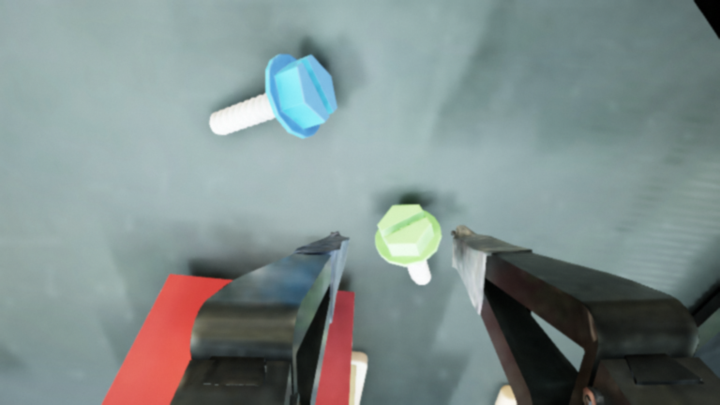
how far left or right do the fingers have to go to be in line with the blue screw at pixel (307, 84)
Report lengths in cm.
Left by 3.5 cm
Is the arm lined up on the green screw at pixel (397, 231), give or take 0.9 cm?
No
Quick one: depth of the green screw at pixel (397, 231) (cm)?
20.9 cm
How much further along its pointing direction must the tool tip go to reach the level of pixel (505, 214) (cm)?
6.5 cm
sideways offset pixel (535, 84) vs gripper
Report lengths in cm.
Right by 6.3 cm
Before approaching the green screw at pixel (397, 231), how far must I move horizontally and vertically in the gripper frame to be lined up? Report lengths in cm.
Right by 0.4 cm, down by 2.3 cm
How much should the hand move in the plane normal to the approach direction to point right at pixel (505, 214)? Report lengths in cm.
Right by 6.5 cm, down by 2.6 cm
